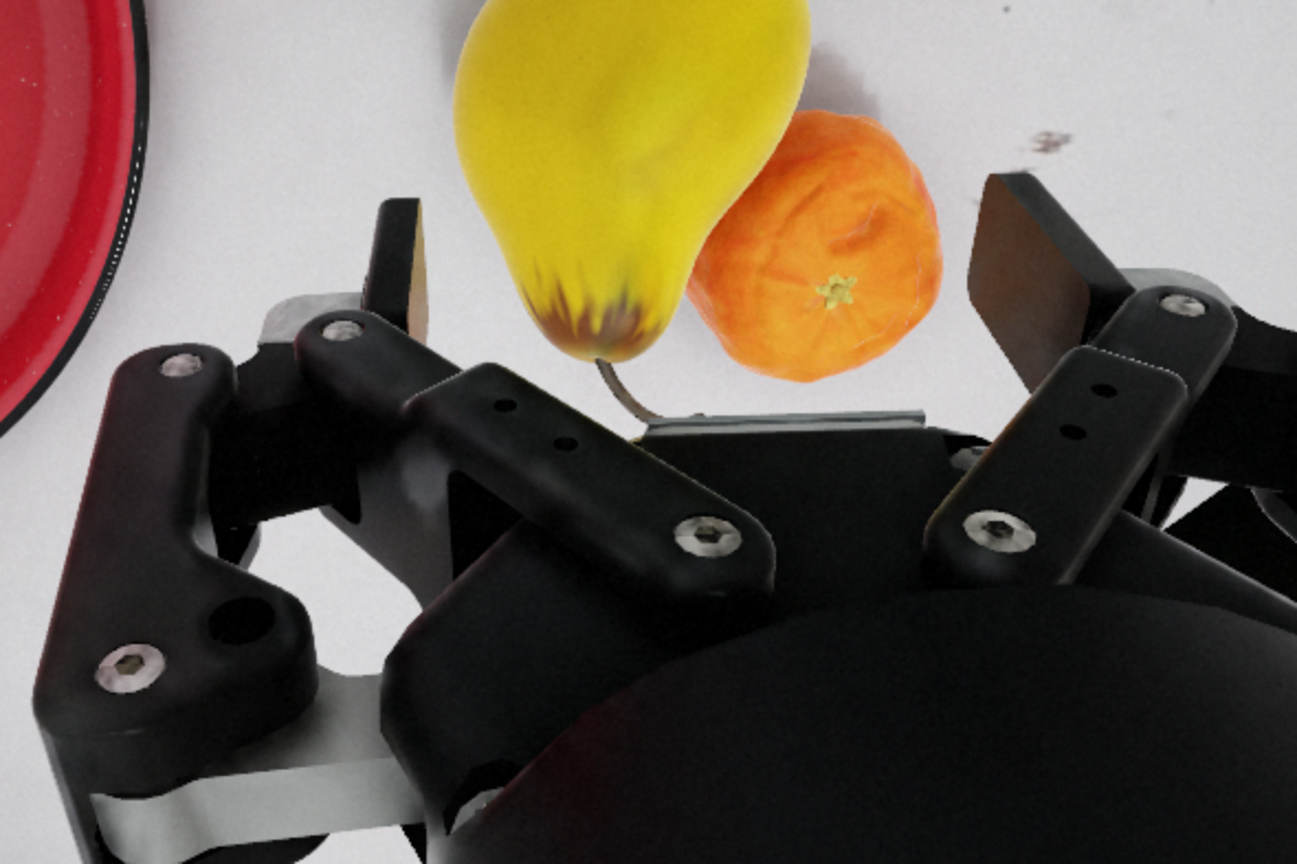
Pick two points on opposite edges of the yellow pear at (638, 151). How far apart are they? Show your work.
Physical size ≈ 6.3 cm
Edges: (455, 72), (740, 195)
Size in the image = sqrt((740 - 455)^2 + (195 - 72)^2) = 310 px
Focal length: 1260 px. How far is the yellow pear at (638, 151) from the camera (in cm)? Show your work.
Distance from the camera = focal length * physical size / size in the image = 1260 * 6.3 / 310 = 25.6 cm
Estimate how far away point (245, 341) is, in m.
0.327
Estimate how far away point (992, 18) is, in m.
0.297
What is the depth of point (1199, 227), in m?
0.313
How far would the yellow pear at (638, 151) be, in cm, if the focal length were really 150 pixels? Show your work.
Distance from the camera = focal length * physical size / size in the image = 150 * 6.3 / 310 = 3.0 cm
